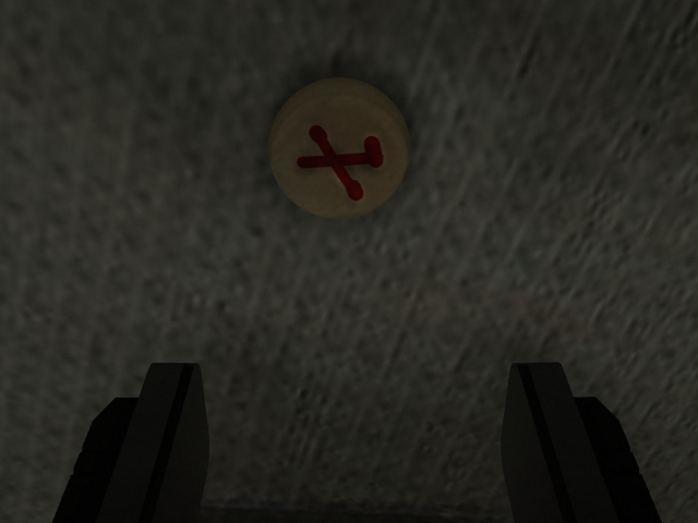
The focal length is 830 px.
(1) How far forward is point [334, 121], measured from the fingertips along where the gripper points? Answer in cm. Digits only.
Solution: 3.8
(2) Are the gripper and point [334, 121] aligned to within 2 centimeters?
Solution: no
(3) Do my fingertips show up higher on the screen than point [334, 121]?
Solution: no
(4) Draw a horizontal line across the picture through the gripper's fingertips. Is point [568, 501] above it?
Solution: no
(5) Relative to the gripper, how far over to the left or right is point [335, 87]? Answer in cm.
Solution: left by 0.3
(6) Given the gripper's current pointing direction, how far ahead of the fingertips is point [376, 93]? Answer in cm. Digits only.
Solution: 4.2
